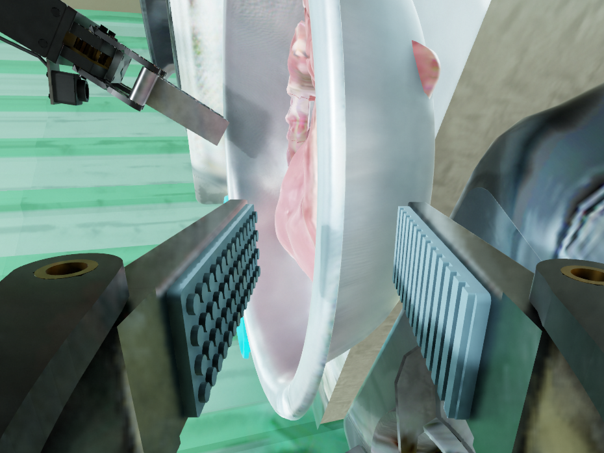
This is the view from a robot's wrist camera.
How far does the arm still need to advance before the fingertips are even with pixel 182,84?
0.370 m
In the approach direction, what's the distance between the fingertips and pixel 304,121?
0.230 m
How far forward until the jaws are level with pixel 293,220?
0.155 m
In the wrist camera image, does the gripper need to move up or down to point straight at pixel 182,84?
Up
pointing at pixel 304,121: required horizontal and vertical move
Left 0.017 m and up 0.029 m
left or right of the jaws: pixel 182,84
Left
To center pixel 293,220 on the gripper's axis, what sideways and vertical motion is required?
Left 0.022 m and down 0.032 m
